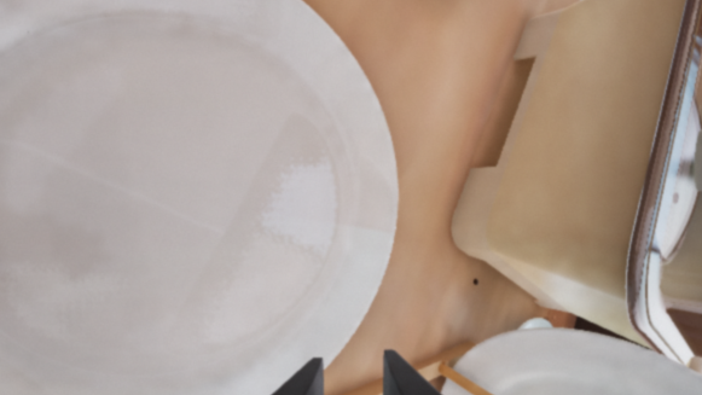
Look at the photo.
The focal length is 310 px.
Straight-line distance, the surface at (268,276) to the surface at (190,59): 13 cm.
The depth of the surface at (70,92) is 14 cm.
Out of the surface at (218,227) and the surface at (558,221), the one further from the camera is the surface at (558,221).
